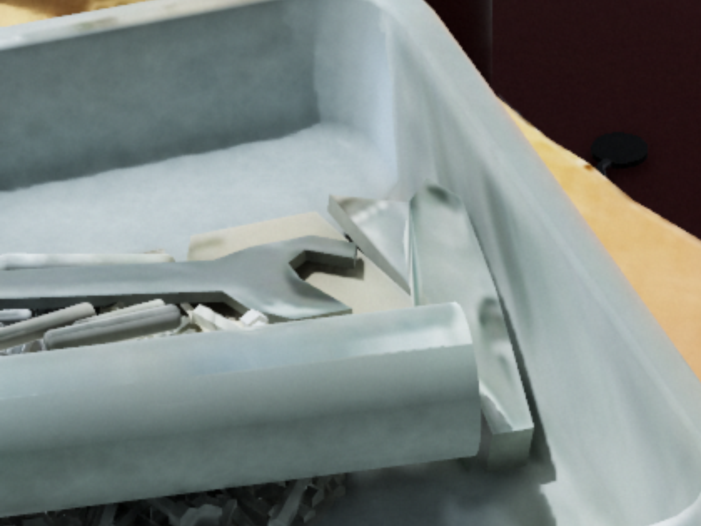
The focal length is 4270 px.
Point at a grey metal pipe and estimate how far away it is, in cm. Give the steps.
Pixel: (131, 393)
Endpoints: (224, 329), (244, 485)
Size in pixels = √((244 - 224)² + (485 - 329)²) = 157 px
Physical size ≈ 4.0 cm
Distance from the camera = focal length × physical size / size in pixels = 4270 × 4.0 / 157 = 108.8 cm
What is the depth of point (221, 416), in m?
1.06
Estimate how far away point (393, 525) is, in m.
1.09
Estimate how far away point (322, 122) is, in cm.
123.8
